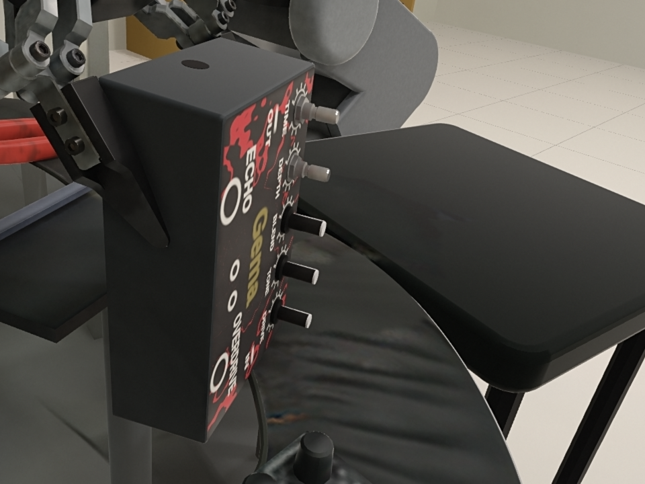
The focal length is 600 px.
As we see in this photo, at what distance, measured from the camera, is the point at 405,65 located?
100.2 centimetres

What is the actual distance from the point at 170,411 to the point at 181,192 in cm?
9.9

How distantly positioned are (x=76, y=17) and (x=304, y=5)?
0.618 metres

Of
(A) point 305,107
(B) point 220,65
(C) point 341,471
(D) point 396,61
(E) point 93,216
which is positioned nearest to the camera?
(C) point 341,471

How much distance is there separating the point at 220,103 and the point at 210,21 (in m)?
0.095

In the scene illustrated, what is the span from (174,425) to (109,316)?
0.054 meters

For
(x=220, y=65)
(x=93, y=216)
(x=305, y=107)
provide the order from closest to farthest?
(x=220, y=65) < (x=305, y=107) < (x=93, y=216)

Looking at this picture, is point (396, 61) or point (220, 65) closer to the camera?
point (220, 65)

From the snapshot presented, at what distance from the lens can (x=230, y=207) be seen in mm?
203

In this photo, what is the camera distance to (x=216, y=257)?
203 mm

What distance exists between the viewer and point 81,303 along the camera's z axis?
0.990 ft

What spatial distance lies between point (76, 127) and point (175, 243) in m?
0.050

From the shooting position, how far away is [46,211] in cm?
36.3

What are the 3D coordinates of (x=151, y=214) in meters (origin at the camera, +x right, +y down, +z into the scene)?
(-0.057, -0.009, 0.198)

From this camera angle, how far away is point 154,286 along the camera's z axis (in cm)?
21.6

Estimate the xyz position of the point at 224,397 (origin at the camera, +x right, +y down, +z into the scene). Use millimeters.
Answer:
(-42, 66, 253)

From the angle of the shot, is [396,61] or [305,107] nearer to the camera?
[305,107]

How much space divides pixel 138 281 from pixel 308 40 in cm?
62.0

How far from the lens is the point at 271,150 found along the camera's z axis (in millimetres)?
229

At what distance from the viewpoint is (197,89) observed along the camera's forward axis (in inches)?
7.71

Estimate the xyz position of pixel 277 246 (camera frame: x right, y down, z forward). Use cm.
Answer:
(-2.1, 0.2, 27.2)

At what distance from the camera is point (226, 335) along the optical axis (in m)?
0.235

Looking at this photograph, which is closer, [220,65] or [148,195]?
[148,195]
